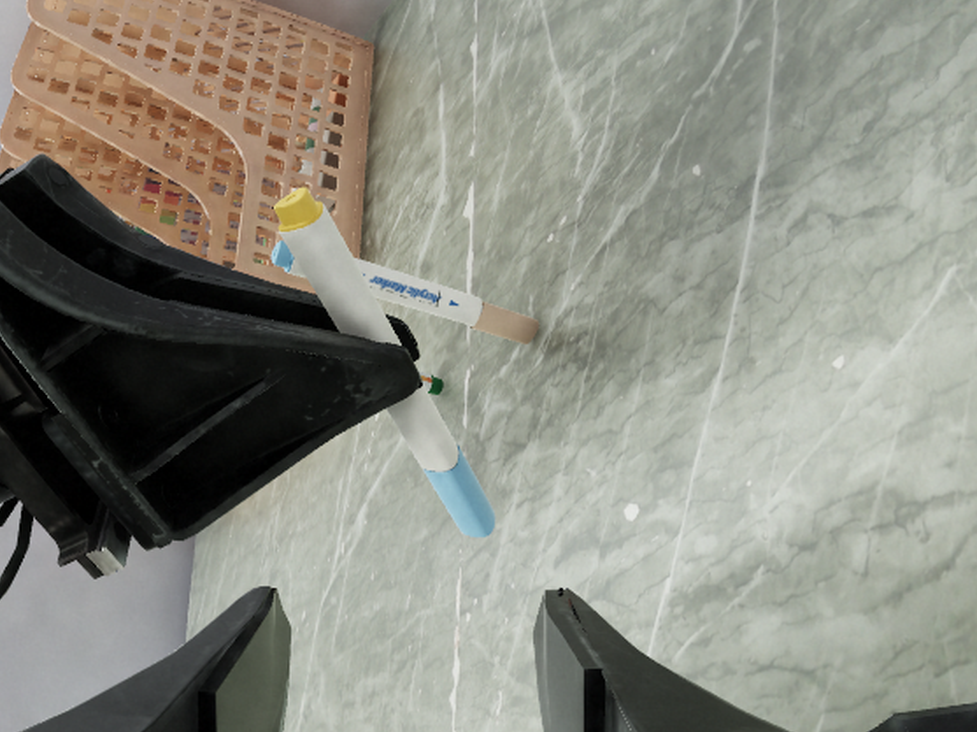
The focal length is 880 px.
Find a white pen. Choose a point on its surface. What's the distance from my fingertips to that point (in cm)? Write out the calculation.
Where the fingertips would meet: pixel (407, 585), depth ≈ 14.3 cm
White pen: pixel (349, 301), depth ≈ 22.3 cm
Ahead = object depth − fingertip depth = 22.3 − 14.3 = 8.0 cm
Right of the fingertips ≈ -1.6 cm
Down from the fingertips ≈ -6.2 cm
Total distance = √(ahead² + right² + down²) = √(8.0² + (-1.6)² + (-6.2)²) = 10.2 cm
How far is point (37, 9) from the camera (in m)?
0.52
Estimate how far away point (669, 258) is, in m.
0.32
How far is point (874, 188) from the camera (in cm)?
23.5
